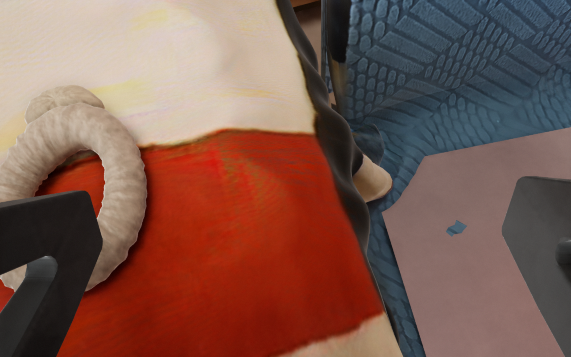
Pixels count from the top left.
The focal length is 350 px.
Are the camera and the spot at (x=46, y=148) separated by more than 8 centimetres? Return a boolean.
True

Depth ordering question: the spot at (x=342, y=137) in front of the tan ridged ring near (x=75, y=127) relative to the camera? Return a boolean.
False

Depth-wise, which is further back, the spot at (x=251, y=197) or the spot at (x=84, y=274)?
spot at (x=251, y=197)

Can you tell how far the spot at (x=187, y=174) is from the camera, in cm? Just the number.
14.0

